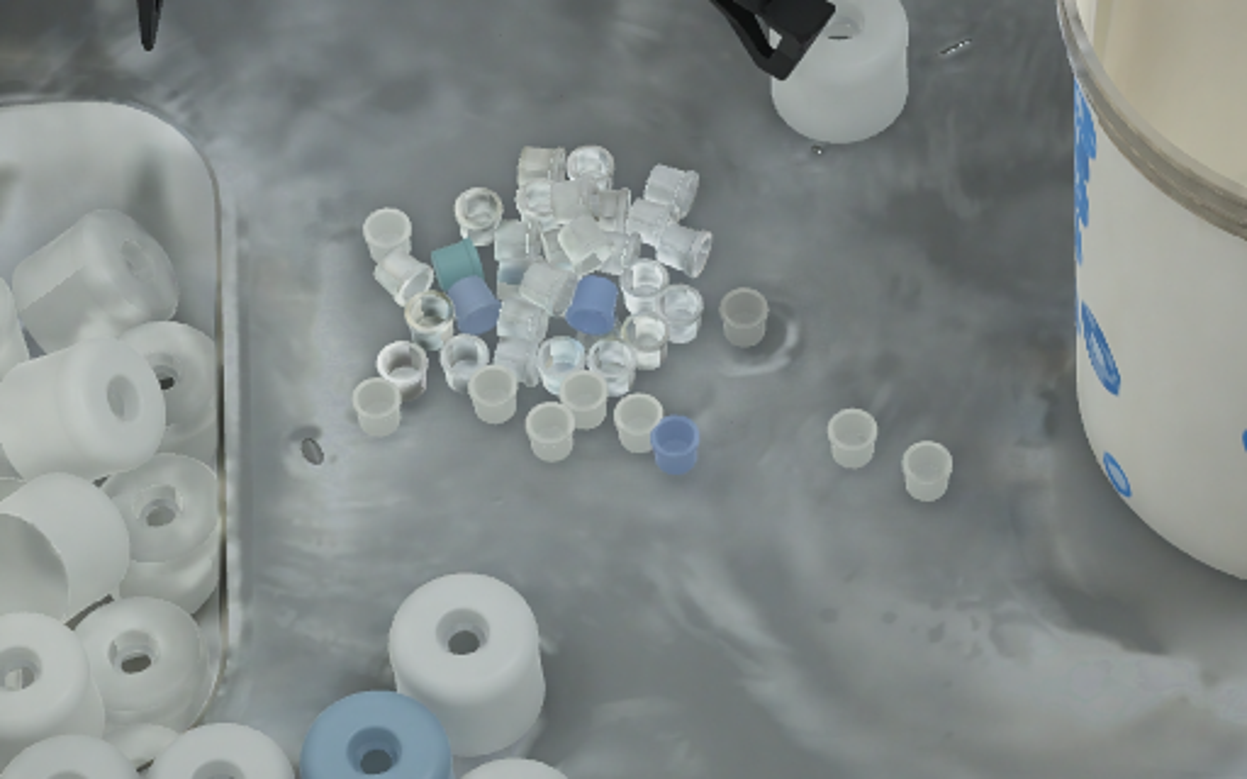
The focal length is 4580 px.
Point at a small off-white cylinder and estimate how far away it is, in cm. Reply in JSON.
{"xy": [549, 424], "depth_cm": 184.4}
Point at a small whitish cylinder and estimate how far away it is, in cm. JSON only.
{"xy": [395, 363], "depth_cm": 186.1}
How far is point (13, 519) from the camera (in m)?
1.919
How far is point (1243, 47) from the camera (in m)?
1.811
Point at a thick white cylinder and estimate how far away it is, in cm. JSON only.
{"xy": [108, 249], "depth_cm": 197.6}
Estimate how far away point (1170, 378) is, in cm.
170.1
